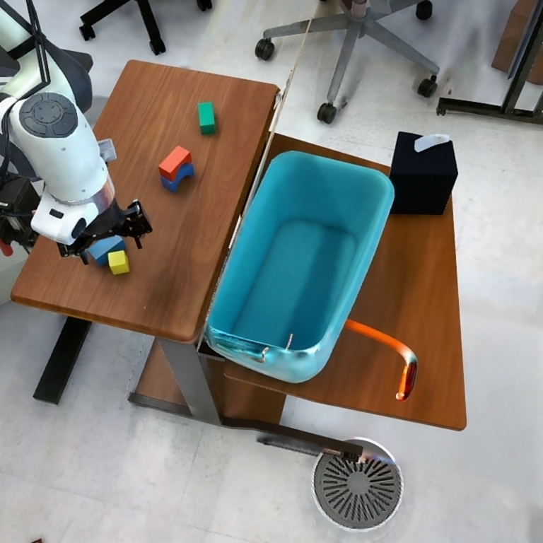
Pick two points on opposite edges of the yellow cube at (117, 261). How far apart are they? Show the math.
Physical size ≈ 4.0 cm
Opposite edges: (116, 251), (120, 273)
Apparent size = √((120 - 116)² + (273 - 251)²) = 22 px
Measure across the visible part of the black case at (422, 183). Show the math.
Physical size ≈ 17.0 cm
Opposite edges: (422, 214), (424, 135)
Apparent size = √((424 - 422)² + (214 - 135)²) = 79 px
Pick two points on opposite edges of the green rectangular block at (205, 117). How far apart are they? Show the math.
Physical size ≈ 6.6 cm
Opposite edges: (204, 102), (208, 134)
Apparent size = √((208 - 204)² + (134 - 102)²) = 32 px
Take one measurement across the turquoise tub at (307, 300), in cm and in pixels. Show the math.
Physical size ≈ 41.8 cm
Opposite edges: (303, 381), (355, 164)
Apparent size = √((355 - 303)² + (381 - 164)²) = 223 px
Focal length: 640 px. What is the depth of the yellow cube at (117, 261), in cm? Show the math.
Distance = focal length × physical size / apparent size = 640 × 4.0 / 22 = 116.4 cm
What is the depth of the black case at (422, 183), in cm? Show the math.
Distance = focal length × physical size / apparent size = 640 × 17.0 / 79 = 137.7 cm
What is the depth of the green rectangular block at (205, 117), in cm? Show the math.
Distance = focal length × physical size / apparent size = 640 × 6.6 / 32 = 132.0 cm
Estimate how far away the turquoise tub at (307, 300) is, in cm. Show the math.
Distance = focal length × physical size / apparent size = 640 × 41.8 / 223 = 120.0 cm
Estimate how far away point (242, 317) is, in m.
1.247
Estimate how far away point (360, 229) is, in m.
1.301
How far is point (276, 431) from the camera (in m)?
1.704
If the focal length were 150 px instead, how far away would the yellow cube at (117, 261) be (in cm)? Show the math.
Distance = focal length × physical size / apparent size = 150 × 4.0 / 22 = 27.3 cm
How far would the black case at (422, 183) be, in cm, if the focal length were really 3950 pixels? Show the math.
Distance = focal length × physical size / apparent size = 3950 × 17.0 / 79 = 850.0 cm
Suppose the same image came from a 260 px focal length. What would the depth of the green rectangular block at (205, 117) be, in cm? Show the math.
Distance = focal length × physical size / apparent size = 260 × 6.6 / 32 = 53.6 cm
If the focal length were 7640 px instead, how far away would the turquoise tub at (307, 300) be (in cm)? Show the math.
Distance = focal length × physical size / apparent size = 7640 × 41.8 / 223 = 1432.1 cm
